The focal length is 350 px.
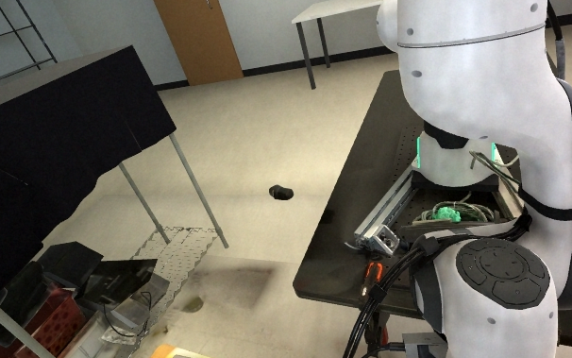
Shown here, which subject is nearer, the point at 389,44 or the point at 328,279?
the point at 389,44

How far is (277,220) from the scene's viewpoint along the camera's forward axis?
208.5cm

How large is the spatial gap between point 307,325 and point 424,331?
45.7 centimetres

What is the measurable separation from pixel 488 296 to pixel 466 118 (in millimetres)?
142

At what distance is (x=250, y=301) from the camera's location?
1641 millimetres

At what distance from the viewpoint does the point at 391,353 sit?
127.0 centimetres

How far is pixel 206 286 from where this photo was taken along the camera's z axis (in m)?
1.798

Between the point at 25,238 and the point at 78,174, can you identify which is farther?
the point at 78,174

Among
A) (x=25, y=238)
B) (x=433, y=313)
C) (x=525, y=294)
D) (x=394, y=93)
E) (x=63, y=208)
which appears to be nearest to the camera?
(x=525, y=294)

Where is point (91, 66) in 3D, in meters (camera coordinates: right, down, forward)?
(-0.690, -0.398, 1.250)

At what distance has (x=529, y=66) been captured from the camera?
257mm

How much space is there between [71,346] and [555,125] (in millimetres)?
1595

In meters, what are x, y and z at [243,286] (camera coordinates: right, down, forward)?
(-0.210, 0.529, 1.730)

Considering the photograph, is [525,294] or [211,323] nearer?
[525,294]

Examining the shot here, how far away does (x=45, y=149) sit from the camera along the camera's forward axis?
1108mm

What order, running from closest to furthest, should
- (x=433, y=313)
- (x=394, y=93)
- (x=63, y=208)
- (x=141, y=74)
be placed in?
(x=433, y=313)
(x=63, y=208)
(x=394, y=93)
(x=141, y=74)

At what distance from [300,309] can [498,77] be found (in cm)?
143.1

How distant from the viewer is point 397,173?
90.4 cm

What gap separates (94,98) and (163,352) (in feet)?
2.967

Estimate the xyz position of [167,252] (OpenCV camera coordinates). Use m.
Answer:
(-0.710, 0.442, 2.117)

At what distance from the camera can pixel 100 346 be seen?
4.703 feet

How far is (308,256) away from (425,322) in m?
0.834

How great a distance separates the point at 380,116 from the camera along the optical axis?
1.224m
